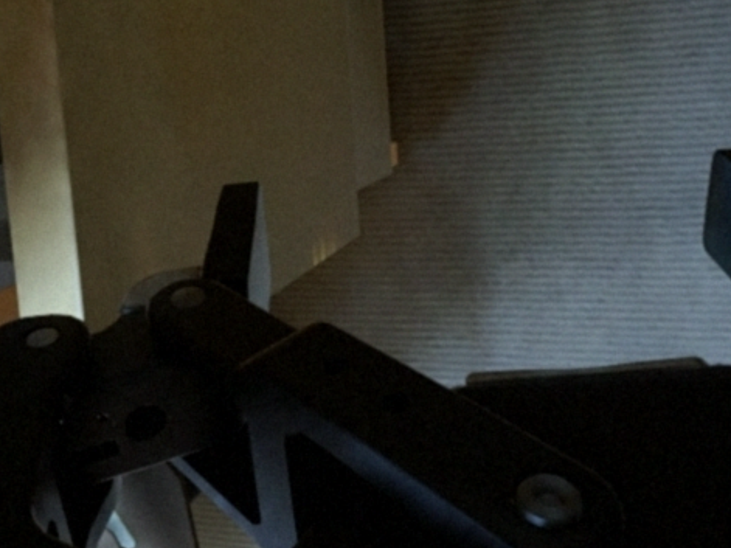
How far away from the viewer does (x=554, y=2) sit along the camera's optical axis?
1.927ft

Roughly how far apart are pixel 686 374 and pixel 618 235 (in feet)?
1.762

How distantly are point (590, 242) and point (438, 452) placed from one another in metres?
0.566

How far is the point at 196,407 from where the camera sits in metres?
0.116

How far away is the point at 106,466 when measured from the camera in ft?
0.378

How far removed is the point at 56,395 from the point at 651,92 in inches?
21.99

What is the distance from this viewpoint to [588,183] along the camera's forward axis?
2.011 feet

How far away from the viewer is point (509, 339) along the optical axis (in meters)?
0.659

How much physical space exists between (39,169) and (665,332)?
0.534 metres

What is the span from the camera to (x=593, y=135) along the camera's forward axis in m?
0.604

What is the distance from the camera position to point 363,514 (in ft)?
0.280

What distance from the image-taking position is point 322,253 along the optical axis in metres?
0.322

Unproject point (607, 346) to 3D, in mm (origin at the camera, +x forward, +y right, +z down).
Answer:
(639, 178, 51)

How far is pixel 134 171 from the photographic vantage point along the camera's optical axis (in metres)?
0.196

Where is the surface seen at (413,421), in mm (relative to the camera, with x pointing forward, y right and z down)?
(85, 5, 14)

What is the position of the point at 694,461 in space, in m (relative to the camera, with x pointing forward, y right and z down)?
(0.089, 0.033, 0.018)

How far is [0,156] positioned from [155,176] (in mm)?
234
